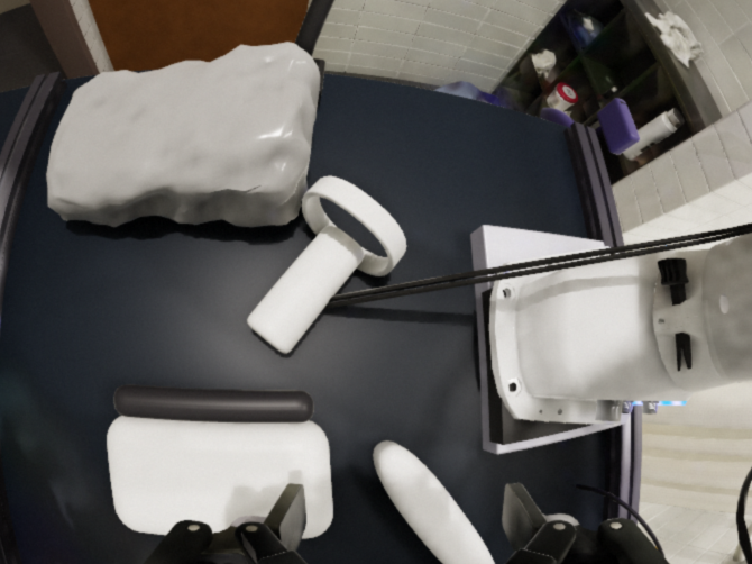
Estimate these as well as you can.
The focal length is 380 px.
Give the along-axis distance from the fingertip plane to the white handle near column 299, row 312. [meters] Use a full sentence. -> The approach depth from the fingertips to the white handle is about 0.114m.
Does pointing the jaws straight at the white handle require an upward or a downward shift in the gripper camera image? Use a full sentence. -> In the camera picture, the vertical way to aim at the white handle is up.
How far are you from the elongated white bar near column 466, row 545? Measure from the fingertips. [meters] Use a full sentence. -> The elongated white bar near column 466, row 545 sits 0.172m from the gripper's fingertips.
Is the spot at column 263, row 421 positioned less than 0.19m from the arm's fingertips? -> Yep.
